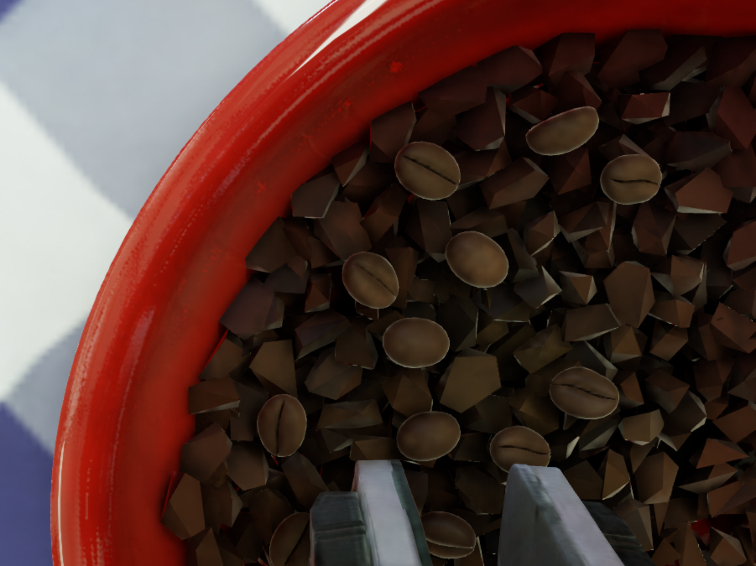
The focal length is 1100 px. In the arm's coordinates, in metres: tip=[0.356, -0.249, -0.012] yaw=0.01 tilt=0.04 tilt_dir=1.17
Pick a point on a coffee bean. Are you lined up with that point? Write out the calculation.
Coffee bean: at (646, 178)
Spot straight below the gripper: (433, 481)
Error right in the image ~ 0.024 m
Error up in the image ~ 0.051 m
Image right, in the arm's axes = (cos(yaw), sin(yaw)) = (cos(0.01), sin(0.01)) = (1.000, 0.010)
Image up, in the arm's axes = (-sin(yaw), cos(yaw)) = (-0.010, 1.000)
Move = error right * image right + error up * image up = 0.024 * (1.000, 0.010) + 0.051 * (-0.010, 1.000) = (0.023, 0.051) m
Goal = tip + move = (0.356, -0.249) + (0.023, 0.051) = (0.379, -0.198) m
Length of the move = sqrt(0.023**2 + 0.051**2) = 0.056 m
Lined up (within 0.02 m)? 0.056 >= 0.02, so no
